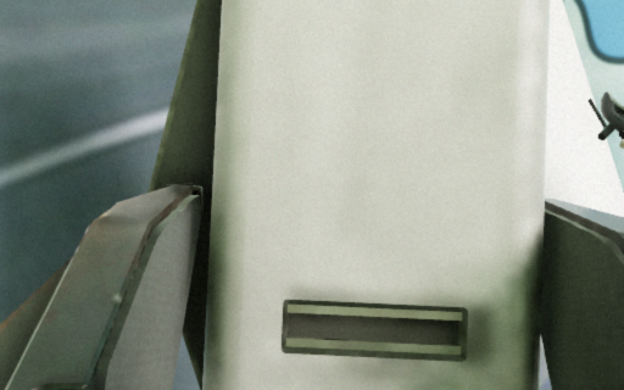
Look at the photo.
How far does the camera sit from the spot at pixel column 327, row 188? around 95mm
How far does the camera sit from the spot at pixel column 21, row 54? around 170mm
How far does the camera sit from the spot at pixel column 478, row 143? around 95mm
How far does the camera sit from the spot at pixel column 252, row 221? around 95mm
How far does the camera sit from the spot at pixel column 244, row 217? around 95mm
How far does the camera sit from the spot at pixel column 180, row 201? around 99mm
